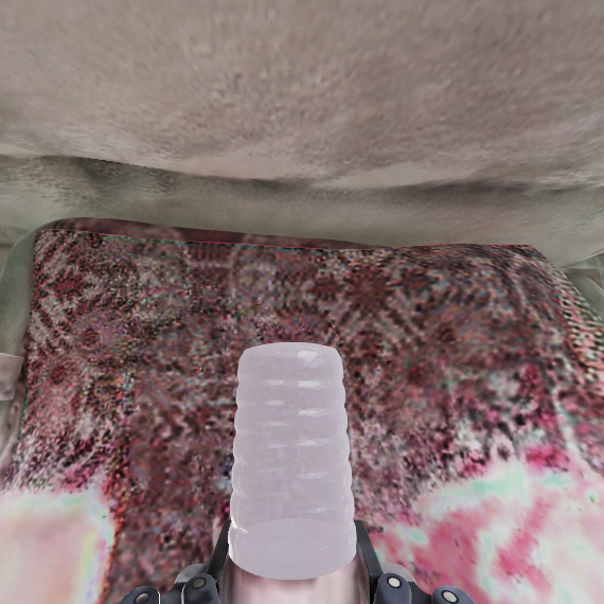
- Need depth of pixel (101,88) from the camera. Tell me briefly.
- Maybe 13.8 cm.
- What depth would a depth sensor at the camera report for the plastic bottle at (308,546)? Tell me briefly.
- Approximately 11.5 cm.
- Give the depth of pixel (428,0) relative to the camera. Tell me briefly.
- It's about 10.8 cm away.
